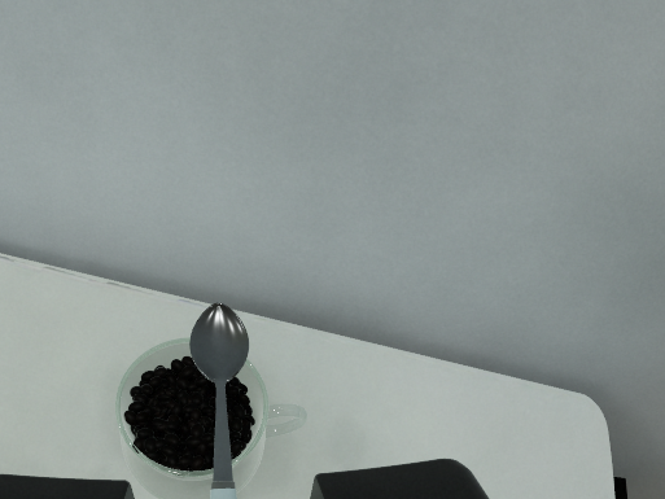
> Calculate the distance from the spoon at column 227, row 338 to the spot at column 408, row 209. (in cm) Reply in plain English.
I get 16.9 centimetres.
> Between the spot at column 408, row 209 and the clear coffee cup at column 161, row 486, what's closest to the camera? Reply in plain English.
It's the clear coffee cup at column 161, row 486.
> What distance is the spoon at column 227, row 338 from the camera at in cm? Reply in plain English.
About 21.0 centimetres.
